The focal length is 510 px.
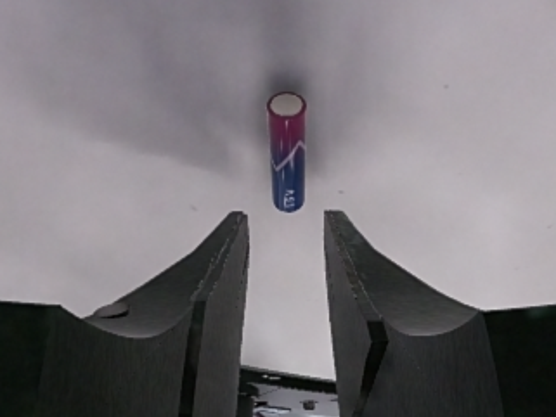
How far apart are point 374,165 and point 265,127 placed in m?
0.037

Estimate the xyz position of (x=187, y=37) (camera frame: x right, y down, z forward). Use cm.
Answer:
(-2.2, -4.1, 11.7)

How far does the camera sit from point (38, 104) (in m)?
0.137

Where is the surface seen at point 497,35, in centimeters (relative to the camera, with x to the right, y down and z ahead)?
(5.4, -4.2, 11.2)

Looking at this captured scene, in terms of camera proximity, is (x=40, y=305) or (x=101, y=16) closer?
(x=40, y=305)

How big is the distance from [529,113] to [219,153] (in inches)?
3.67

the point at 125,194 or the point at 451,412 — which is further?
the point at 125,194

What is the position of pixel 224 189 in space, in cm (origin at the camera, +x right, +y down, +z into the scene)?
(-1.8, -0.6, 17.0)

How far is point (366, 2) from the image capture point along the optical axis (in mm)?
107

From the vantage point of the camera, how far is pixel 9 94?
0.133 meters

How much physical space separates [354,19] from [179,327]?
79 mm

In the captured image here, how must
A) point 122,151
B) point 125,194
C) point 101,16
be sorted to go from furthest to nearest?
point 125,194 → point 122,151 → point 101,16

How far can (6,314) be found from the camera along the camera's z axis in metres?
0.035

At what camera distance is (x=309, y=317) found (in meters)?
0.266

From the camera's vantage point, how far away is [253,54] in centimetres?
12.1

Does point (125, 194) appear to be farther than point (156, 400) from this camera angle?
Yes

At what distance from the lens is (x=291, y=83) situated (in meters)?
0.129

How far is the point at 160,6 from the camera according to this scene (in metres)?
0.109

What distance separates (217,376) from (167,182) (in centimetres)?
8.6

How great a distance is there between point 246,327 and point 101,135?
16.5 cm

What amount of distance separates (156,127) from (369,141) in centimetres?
6.2

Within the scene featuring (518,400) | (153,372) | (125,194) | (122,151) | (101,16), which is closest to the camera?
(518,400)

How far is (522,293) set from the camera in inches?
9.53
